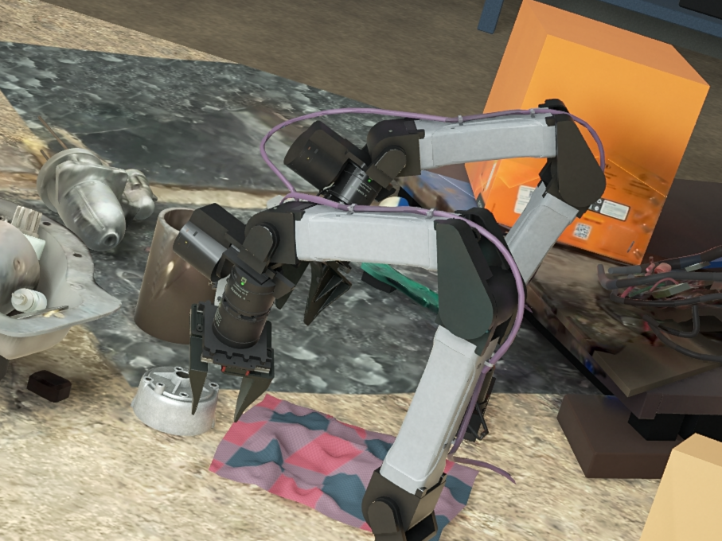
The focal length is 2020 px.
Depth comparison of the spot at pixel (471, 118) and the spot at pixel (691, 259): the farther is the spot at pixel (691, 259).
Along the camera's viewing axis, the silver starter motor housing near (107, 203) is 2.94 meters out.
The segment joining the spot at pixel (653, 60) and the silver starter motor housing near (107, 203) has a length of 0.86 meters.
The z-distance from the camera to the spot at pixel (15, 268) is 2.45 meters.
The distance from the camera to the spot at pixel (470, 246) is 2.11 meters.
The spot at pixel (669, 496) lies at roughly 2.34 meters from the camera.
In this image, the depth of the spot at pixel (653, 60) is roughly 3.09 meters.
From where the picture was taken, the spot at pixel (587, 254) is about 3.13 meters away.
